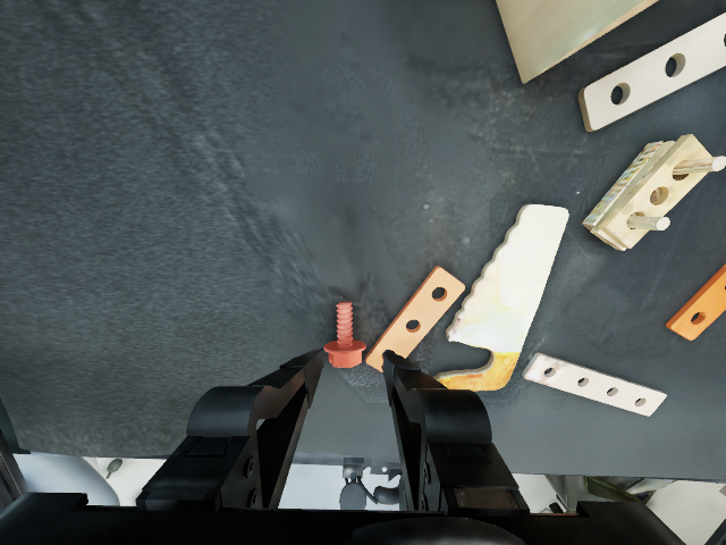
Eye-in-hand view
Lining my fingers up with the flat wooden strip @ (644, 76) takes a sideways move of 19.1 centimetres right.
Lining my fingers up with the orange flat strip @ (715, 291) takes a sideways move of 30.8 centimetres right.
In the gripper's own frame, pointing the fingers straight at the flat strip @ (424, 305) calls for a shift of 5.8 centimetres right and 2.1 centimetres up.
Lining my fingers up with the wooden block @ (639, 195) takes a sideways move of 19.6 centimetres right.
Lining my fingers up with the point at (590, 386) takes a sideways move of 22.7 centimetres right.
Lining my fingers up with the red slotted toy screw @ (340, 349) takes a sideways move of 1.1 centimetres left.
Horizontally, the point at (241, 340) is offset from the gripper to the left.
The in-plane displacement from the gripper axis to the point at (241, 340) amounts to 10.3 centimetres left and 1.3 centimetres down.
